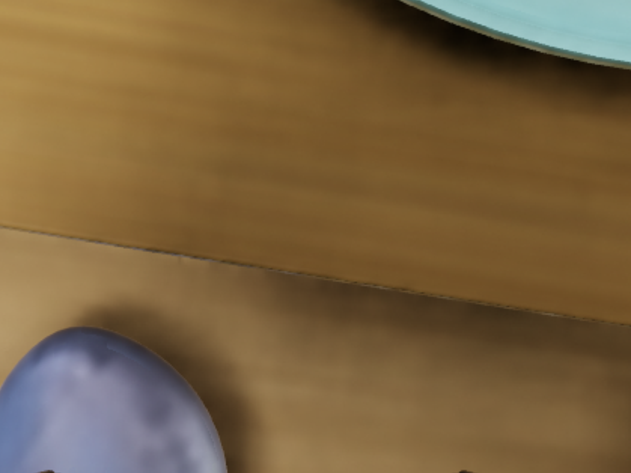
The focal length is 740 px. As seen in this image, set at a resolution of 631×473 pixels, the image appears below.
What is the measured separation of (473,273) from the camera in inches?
5.53

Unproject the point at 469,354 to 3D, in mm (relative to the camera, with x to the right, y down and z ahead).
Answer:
(48, 37, 242)

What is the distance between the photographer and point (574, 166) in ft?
0.474

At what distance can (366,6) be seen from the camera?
0.142 m

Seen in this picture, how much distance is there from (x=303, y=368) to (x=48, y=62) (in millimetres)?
133

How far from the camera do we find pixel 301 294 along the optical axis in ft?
0.777

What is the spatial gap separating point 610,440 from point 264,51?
178mm

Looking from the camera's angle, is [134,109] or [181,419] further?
[181,419]

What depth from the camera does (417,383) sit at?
0.784 ft

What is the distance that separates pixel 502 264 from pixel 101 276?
0.444 ft

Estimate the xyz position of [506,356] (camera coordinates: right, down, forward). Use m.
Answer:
(0.061, 0.038, 0.243)

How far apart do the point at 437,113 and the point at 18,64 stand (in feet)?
0.261

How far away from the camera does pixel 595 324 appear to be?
0.811 ft

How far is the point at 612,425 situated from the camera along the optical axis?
0.245m

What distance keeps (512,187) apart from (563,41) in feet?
0.100

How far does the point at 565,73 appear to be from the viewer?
0.146 metres

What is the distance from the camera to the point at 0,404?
188 mm

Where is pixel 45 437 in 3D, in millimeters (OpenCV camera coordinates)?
(-66, 49, 180)

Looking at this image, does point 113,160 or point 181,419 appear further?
point 181,419
